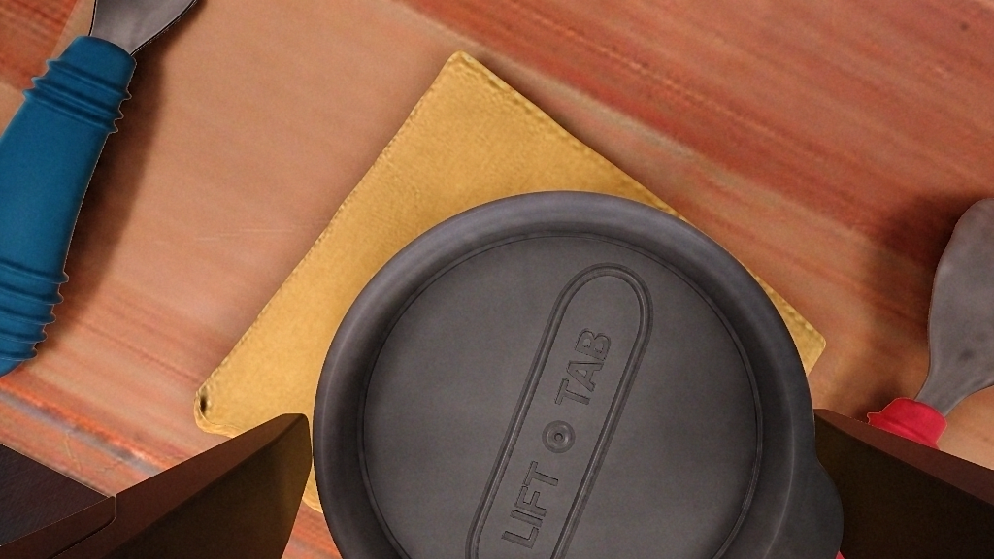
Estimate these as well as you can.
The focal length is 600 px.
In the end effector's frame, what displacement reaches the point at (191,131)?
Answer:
It's 8.5 cm to the left, 5.2 cm up and 5.4 cm forward.
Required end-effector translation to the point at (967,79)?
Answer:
Looks like 10.1 cm to the right, 6.4 cm up and 5.5 cm forward.
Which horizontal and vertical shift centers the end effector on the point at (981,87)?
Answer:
10.4 cm to the right and 6.2 cm up, roughly.
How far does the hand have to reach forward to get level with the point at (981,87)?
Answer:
5.5 cm ahead.
